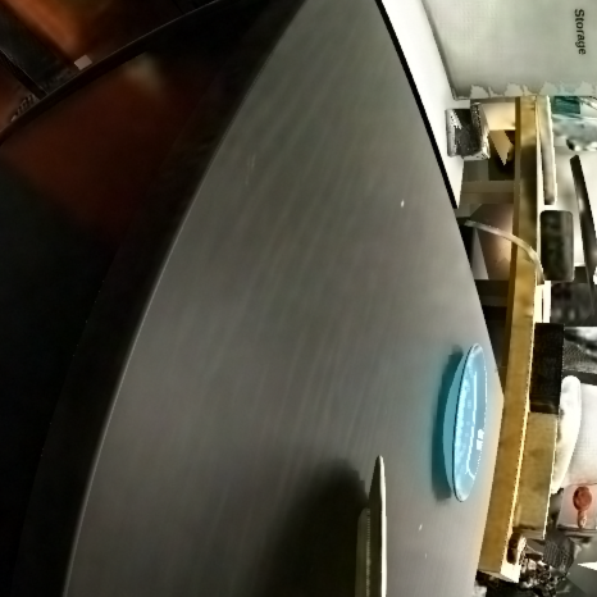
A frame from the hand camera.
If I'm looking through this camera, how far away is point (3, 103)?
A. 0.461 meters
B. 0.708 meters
B
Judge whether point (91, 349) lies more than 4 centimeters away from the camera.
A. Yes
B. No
A
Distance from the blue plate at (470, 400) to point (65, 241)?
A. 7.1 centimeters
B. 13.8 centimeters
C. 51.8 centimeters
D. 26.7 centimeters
D
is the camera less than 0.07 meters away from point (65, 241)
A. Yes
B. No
B
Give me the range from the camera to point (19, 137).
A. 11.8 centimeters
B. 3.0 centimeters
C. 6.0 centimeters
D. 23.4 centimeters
D
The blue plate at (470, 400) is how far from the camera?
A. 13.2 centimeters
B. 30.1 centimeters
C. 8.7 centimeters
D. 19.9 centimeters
B
